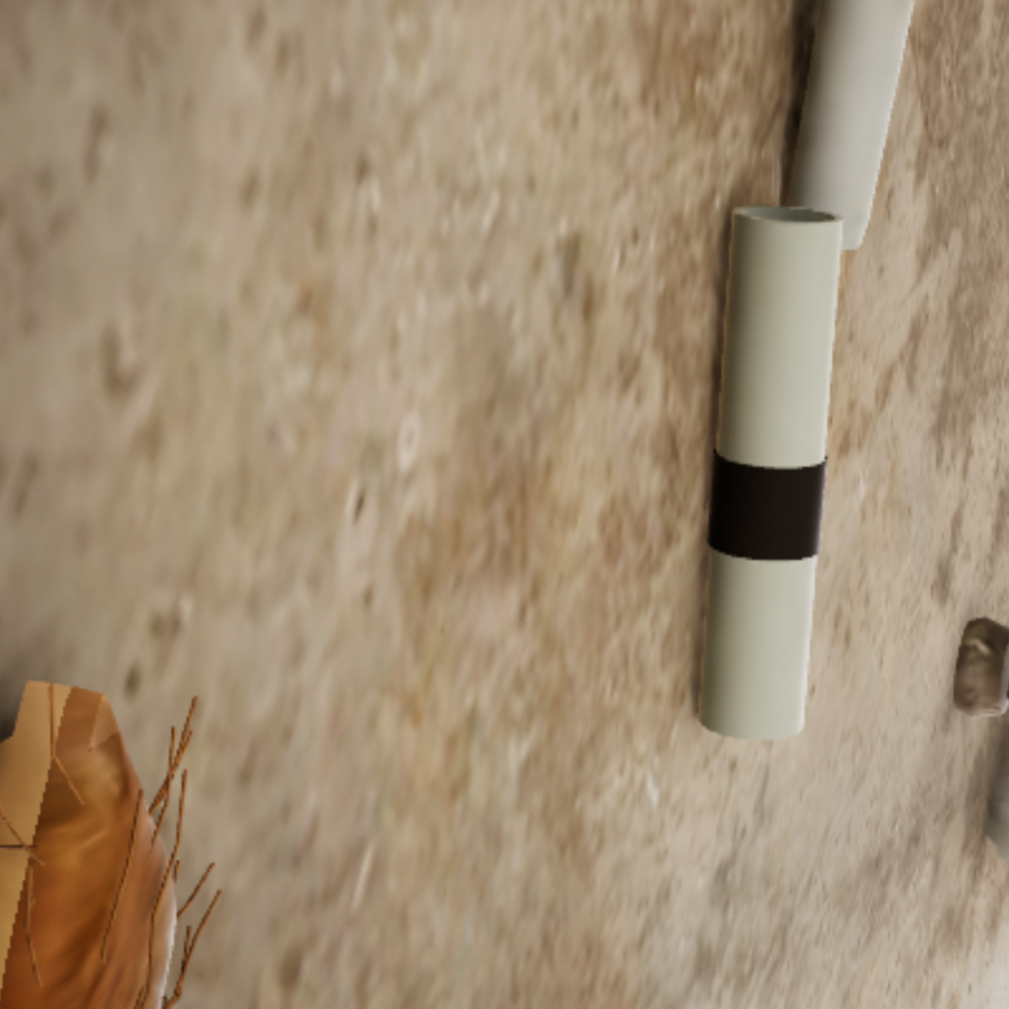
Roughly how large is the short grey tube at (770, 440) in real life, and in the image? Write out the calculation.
True span ≈ 8.9 cm
Endpoints: (751, 738), (786, 207)
Apparent span = √((786 - 751)² + (738 - 207)²) = 532 px
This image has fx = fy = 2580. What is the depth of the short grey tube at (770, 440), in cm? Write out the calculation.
Depth = focal length · true span / apparent span = 2580 · 8.9 / 532 = 43.2 cm
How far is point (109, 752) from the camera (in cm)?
22.0
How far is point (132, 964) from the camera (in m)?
0.226
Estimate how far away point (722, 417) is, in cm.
42.1
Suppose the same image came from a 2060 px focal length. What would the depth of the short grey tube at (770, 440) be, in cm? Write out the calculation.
Depth = focal length · true span / apparent span = 2060 · 8.9 / 532 = 34.5 cm
